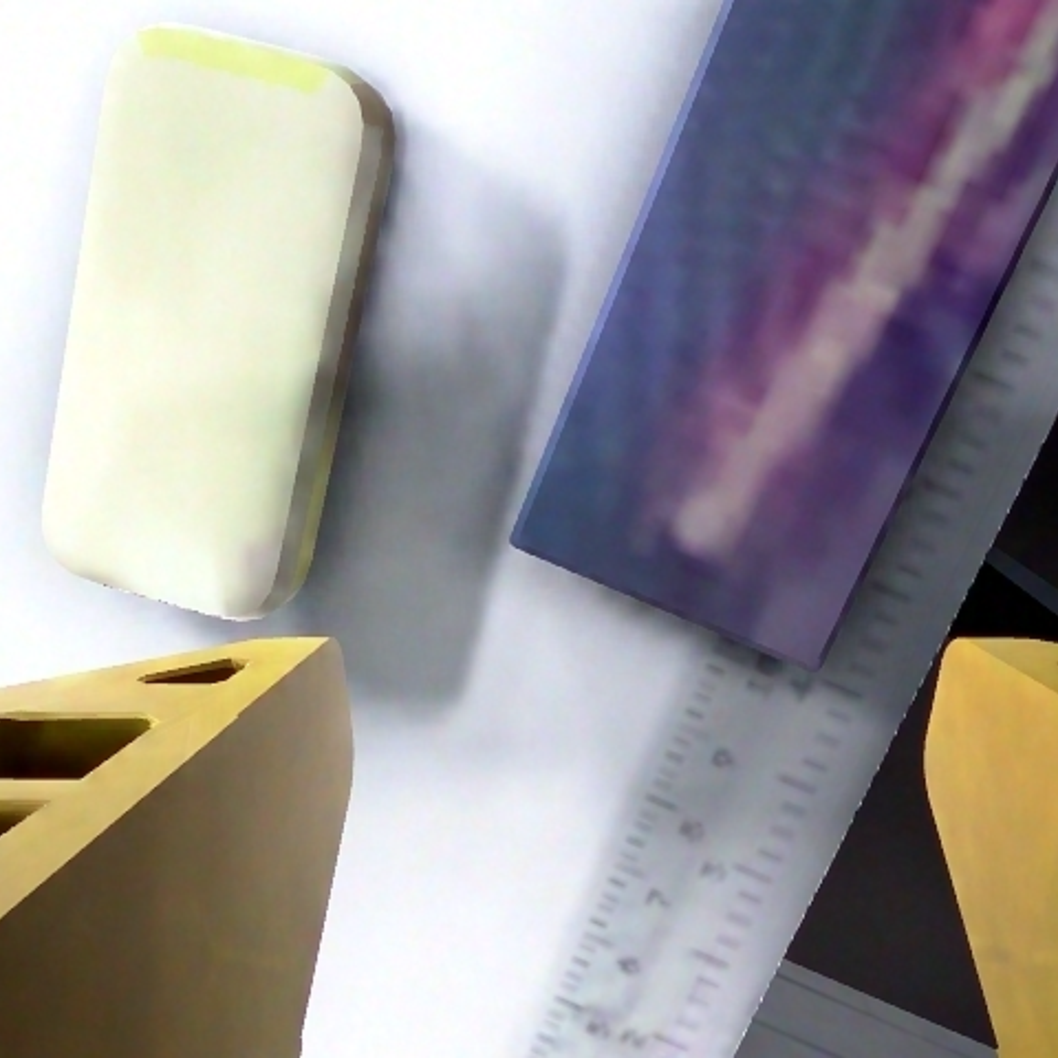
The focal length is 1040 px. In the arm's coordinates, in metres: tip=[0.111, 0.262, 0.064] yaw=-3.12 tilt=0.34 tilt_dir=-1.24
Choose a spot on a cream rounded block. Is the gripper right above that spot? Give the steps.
Cream rounded block: pixel (263, 135)
Spot straight below the gripper: (648, 598)
Offset right in the picture ≈ -0.039 m
Offset up in the picture ≈ 0.048 m
Picture right, in the arm's axes = (cos(yaw), sin(yaw)) = (cos(-3.12), sin(-3.12)) = (-1.000, -0.022)
Picture up, in the arm's axes = (-sin(yaw), cos(yaw)) = (0.022, -1.000)
Move = offset right × picture right + offset up × picture up = -0.039 × (-1.000, -0.022) + 0.048 × (0.022, -1.000) = (0.040, -0.047) m
Goal = tip + move = (0.111, 0.262) + (0.040, -0.047) = (0.151, 0.215) m
Length of the move = √(0.040² + (-0.047)²) = 0.062 m
Lined up (within 0.02 m)? 0.062 ≥ 0.02, so no
